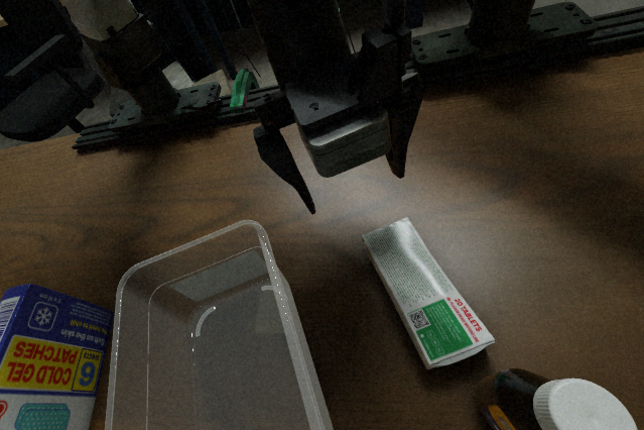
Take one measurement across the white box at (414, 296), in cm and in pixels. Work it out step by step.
Physical size: about 5.2 cm
Endpoints: (395, 307), (448, 279)
Size in pixels = sqrt((448 - 395)^2 + (307 - 279)^2) = 60 px
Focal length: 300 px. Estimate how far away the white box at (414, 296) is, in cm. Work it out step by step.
Distance = focal length * physical size / size in pixels = 300 * 5.2 / 60 = 26.0 cm
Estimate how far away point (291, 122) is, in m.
0.249
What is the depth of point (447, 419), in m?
0.224
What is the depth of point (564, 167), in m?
0.310
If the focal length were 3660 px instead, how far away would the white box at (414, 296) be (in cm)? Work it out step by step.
Distance = focal length * physical size / size in pixels = 3660 * 5.2 / 60 = 317.2 cm
